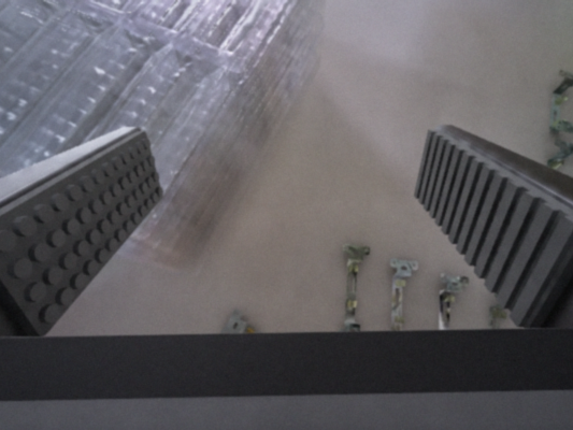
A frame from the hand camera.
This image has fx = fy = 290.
Judging by depth only, is the metal bracket at pixel (397,315) nearer to the viewer than point (516,227)? Yes or no?
No.
Which one is more in the foreground, point (241,249) or point (543,67)?
Between point (241,249) and point (543,67), the lens is nearest to point (241,249).
Distance of point (550,71) from the lens? Answer in inches.
From the viewpoint of this photo, point (550,71) is 16.6 in away.
